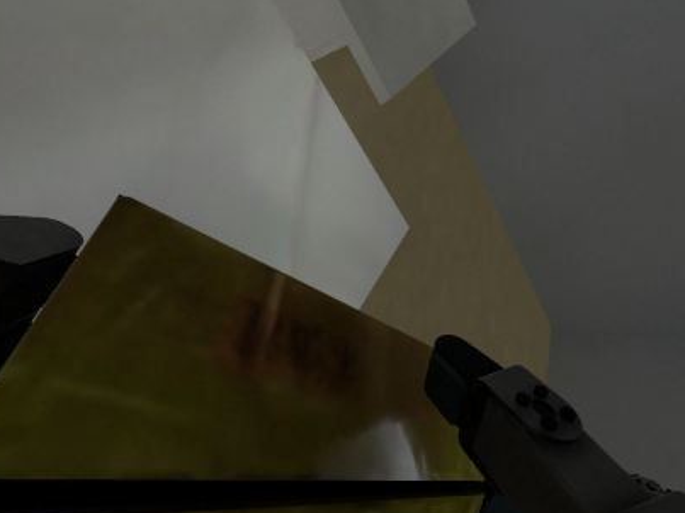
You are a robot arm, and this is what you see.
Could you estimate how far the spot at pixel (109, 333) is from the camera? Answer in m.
0.069 m from the camera.

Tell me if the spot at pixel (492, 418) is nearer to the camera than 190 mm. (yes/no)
Yes.

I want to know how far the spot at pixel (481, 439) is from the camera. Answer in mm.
The camera is 109 mm from the spot at pixel (481, 439).

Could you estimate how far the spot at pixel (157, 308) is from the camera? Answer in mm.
Roughly 79 mm.

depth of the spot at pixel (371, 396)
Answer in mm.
The depth is 131 mm.

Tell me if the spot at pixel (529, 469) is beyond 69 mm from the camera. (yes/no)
Yes.

